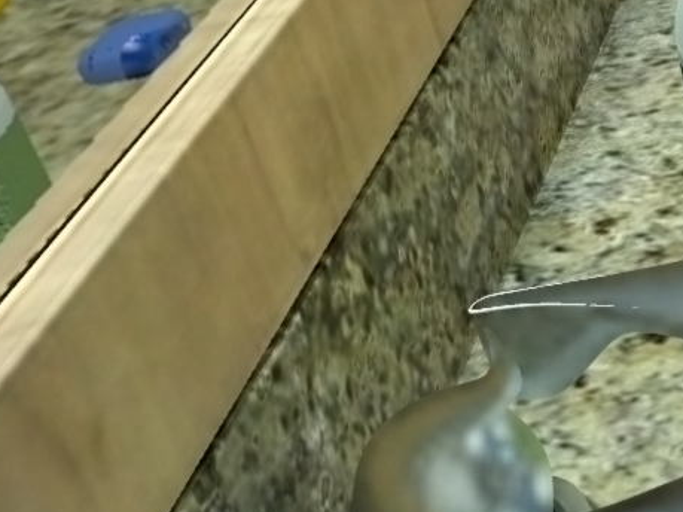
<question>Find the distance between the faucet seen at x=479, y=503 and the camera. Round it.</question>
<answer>0.30 meters.</answer>
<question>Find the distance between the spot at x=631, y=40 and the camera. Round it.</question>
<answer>0.64 meters.</answer>
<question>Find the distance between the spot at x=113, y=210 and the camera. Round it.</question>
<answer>0.33 meters.</answer>
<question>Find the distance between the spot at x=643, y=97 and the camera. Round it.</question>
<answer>0.60 meters.</answer>
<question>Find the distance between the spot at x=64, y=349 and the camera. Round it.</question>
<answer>0.30 meters.</answer>
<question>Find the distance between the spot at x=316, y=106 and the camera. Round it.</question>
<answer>0.41 meters.</answer>
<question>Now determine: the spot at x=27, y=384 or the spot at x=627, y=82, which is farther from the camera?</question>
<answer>The spot at x=627, y=82.</answer>
